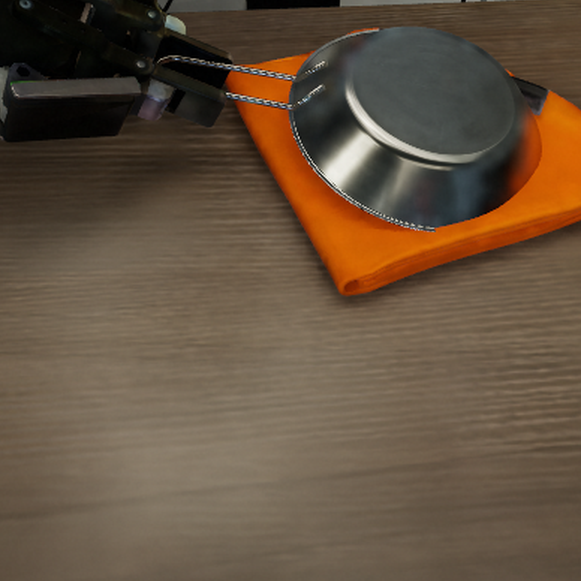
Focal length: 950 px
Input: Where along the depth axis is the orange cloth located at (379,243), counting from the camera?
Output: 44.8 cm
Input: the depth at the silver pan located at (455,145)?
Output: 45.2 cm
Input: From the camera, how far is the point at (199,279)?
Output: 45.6 cm
